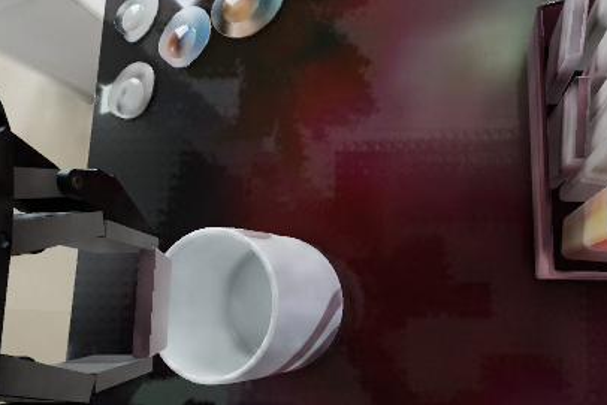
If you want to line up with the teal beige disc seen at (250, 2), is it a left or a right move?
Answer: right
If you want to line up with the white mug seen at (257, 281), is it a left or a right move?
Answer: right
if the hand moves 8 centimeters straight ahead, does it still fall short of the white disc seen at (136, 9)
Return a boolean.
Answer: True
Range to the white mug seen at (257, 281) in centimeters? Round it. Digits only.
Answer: 28
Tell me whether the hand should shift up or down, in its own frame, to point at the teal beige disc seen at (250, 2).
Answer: up
